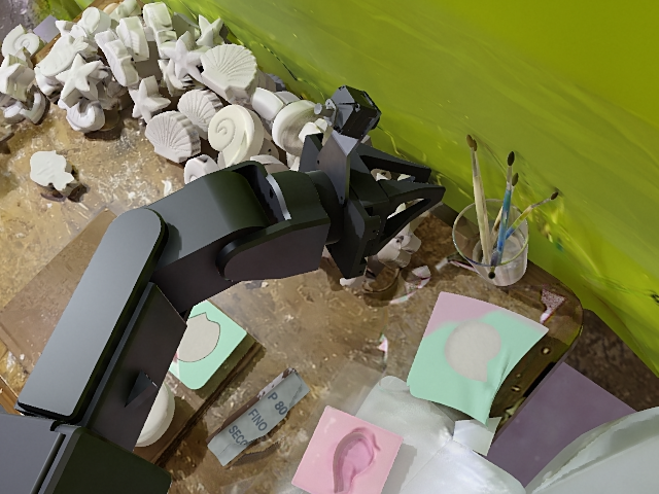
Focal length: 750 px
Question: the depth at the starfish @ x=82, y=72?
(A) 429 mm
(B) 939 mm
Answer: (B)

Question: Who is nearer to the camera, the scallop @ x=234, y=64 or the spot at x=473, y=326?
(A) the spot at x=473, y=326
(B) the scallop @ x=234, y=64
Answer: (A)

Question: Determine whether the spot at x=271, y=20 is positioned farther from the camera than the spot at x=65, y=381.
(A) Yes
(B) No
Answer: (A)

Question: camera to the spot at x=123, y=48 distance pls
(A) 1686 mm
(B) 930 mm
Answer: (B)

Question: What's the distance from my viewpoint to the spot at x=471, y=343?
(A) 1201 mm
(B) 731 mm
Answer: (B)

